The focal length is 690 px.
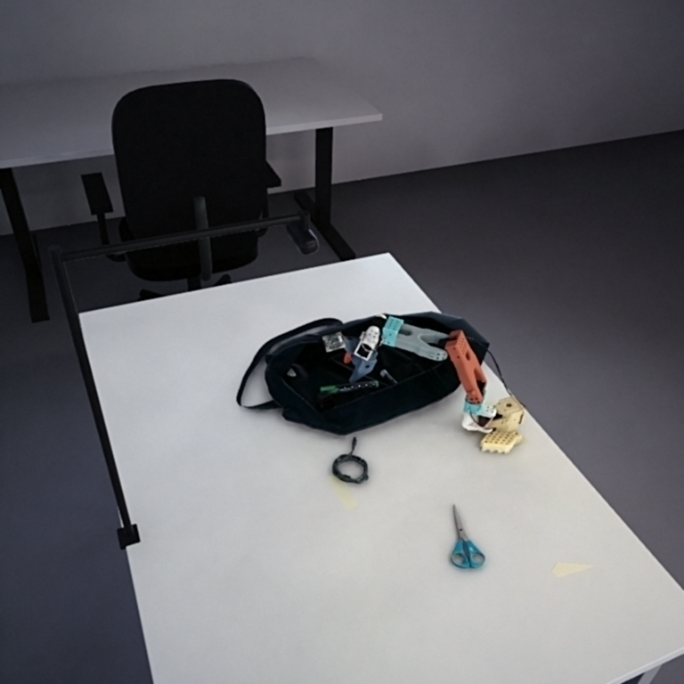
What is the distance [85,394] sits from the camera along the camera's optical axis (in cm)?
254.7

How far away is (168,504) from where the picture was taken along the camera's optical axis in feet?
4.122

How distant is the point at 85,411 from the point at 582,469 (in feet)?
5.767

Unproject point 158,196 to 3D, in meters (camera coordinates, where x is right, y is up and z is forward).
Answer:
(-0.573, 0.456, 2.151)

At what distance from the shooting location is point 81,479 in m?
2.236

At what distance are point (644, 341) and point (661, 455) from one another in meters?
0.663

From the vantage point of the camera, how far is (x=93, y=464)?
2287 millimetres

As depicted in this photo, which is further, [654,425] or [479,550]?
[654,425]

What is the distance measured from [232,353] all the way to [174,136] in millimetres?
800

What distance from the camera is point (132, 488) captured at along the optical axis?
4.206ft

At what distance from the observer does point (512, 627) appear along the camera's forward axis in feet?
3.588

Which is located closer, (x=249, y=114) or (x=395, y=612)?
(x=395, y=612)

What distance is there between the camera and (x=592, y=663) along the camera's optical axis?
1.053 meters

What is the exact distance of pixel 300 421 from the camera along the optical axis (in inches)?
55.18

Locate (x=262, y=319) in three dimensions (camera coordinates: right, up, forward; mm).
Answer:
(-197, 56, 1701)

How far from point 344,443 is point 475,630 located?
441mm

